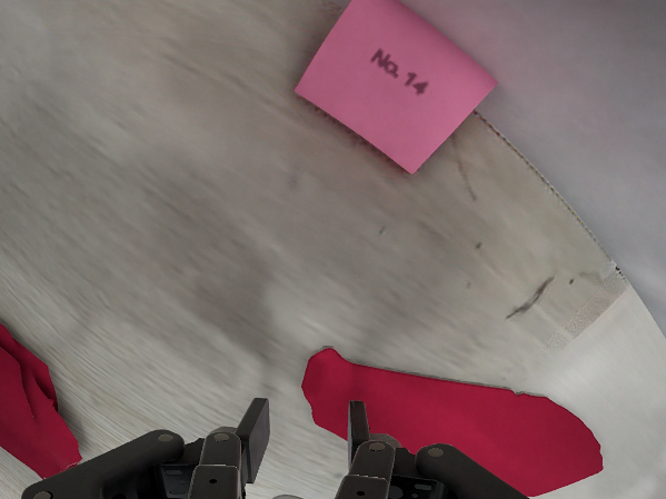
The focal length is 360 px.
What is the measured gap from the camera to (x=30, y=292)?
14.9cm

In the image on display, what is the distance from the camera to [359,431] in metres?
0.12

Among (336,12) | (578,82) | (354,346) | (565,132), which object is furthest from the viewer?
(354,346)

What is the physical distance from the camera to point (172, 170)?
0.465 feet

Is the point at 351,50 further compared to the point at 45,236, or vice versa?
the point at 45,236

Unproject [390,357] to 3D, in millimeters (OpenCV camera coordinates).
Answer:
(27, 50, 163)

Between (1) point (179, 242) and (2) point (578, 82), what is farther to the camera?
(1) point (179, 242)

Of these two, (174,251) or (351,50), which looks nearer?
(351,50)

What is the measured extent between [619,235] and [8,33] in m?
0.34

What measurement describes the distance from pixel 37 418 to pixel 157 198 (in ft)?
0.54

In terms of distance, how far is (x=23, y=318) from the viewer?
152 millimetres

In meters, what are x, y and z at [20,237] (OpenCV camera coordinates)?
(-0.166, -0.007, 0.143)

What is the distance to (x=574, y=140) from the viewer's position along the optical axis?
105mm

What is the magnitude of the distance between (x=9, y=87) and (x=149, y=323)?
15.4 cm

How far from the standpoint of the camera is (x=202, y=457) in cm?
9.2

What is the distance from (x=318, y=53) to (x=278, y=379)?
0.467 ft

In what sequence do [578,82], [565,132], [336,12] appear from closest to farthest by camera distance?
1. [578,82]
2. [565,132]
3. [336,12]

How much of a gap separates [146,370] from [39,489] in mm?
105

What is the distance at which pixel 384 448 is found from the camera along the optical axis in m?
0.10

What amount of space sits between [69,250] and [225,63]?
115 millimetres

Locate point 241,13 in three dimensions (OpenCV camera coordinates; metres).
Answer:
(-0.039, -0.101, 0.129)

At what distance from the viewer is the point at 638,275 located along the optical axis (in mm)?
146

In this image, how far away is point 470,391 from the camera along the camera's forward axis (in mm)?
167
